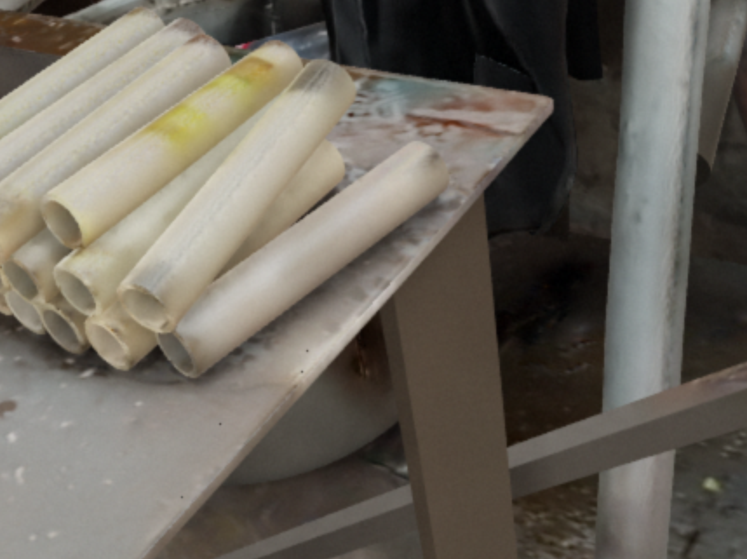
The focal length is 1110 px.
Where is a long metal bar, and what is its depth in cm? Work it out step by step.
Position in the image: (685, 411)
Edges: (643, 398), (661, 452)
Apparent size = sqrt((661 - 643)^2 + (452 - 398)^2) = 57 px
Physical size ≈ 3.4 cm
Distance from the camera = focal length * physical size / apparent size = 1110 * 3.4 / 57 = 66.2 cm
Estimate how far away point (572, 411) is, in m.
1.348
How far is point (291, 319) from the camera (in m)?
0.395
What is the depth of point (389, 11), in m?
1.022
